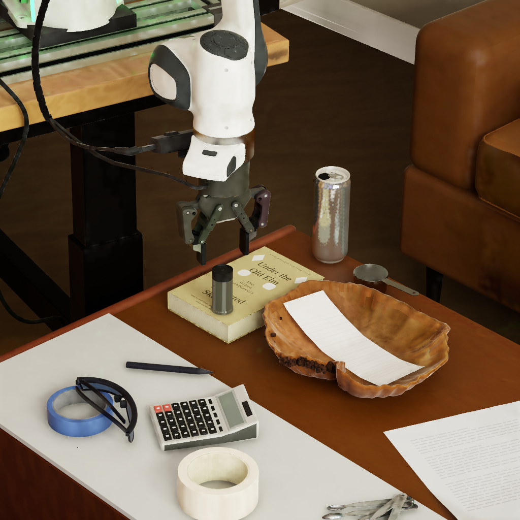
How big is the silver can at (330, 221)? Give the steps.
Actual span ≈ 15.6 cm
Opposite edges: (328, 263), (333, 166)
Span in the image = sqrt((333 - 328)^2 + (263 - 166)^2) = 97 px
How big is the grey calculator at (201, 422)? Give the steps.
Actual span ≈ 13.9 cm
Opposite edges: (155, 433), (254, 410)
Span in the image = sqrt((254 - 155)^2 + (433 - 410)^2) = 102 px
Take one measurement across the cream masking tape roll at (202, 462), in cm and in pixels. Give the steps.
Actual span ≈ 10.5 cm
Opposite edges: (177, 483), (258, 483)
Span in the image = 258 - 177 = 81 px
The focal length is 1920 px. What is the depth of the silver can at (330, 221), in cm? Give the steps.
Distance from the camera = focal length * actual span / span in the image = 1920 * 15.6 / 97 = 308.8 cm
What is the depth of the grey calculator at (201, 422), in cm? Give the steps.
Distance from the camera = focal length * actual span / span in the image = 1920 * 13.9 / 102 = 261.6 cm
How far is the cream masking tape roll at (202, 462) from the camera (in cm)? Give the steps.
Distance from the camera = focal length * actual span / span in the image = 1920 * 10.5 / 81 = 248.9 cm
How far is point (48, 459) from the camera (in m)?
2.61
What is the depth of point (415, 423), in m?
2.70
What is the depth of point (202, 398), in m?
2.71
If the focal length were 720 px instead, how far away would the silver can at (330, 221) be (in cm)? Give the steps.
Distance from the camera = focal length * actual span / span in the image = 720 * 15.6 / 97 = 115.8 cm
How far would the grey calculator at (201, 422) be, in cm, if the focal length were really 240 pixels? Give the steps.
Distance from the camera = focal length * actual span / span in the image = 240 * 13.9 / 102 = 32.7 cm
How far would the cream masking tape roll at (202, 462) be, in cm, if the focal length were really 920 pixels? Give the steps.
Distance from the camera = focal length * actual span / span in the image = 920 * 10.5 / 81 = 119.3 cm
